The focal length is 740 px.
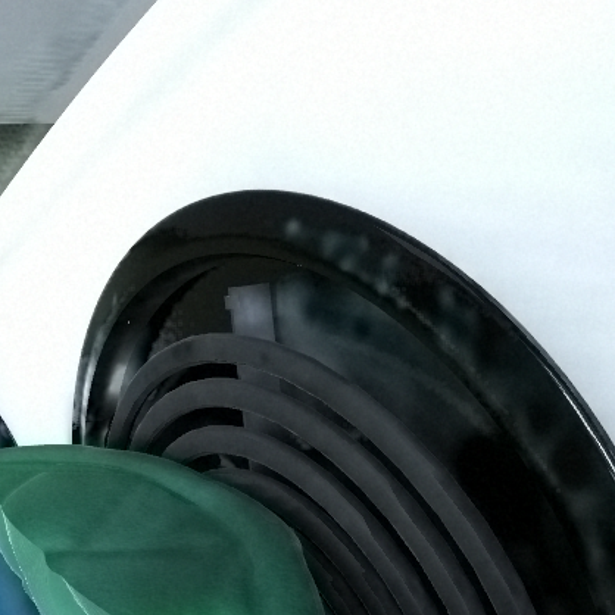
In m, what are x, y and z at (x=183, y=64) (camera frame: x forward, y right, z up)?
(0.191, -0.034, 0.066)

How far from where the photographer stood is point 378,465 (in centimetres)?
14.9

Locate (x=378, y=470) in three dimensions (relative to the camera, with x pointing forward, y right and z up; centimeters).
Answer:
(14.8, 1.4, -3.3)

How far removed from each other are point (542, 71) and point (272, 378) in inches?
4.10

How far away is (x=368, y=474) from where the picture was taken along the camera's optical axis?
0.148 m

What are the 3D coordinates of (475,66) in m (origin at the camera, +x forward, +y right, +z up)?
(0.129, 0.031, 0.045)

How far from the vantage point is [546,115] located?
0.394 feet

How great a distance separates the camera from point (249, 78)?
0.576ft

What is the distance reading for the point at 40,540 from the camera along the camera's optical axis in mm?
167

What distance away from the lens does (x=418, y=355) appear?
15.8 centimetres

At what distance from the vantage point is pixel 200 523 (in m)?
0.163

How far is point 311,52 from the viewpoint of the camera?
0.159 m

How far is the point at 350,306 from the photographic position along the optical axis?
0.171 meters
